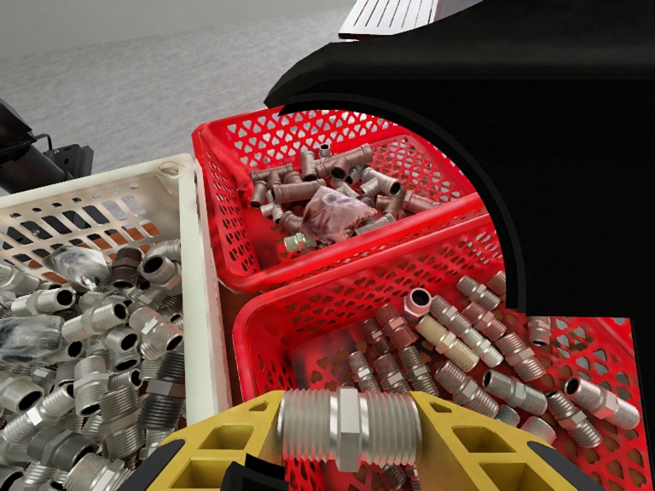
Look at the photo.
- depth at the straight fitting near (354,429): 7.4 centimeters
- camera-nearest of the white basket near (172,208) and the red basket near (259,315): The red basket
- point (163,310) distance to camera: 26.0 centimeters
- camera depth of point (6,147): 29.6 centimeters
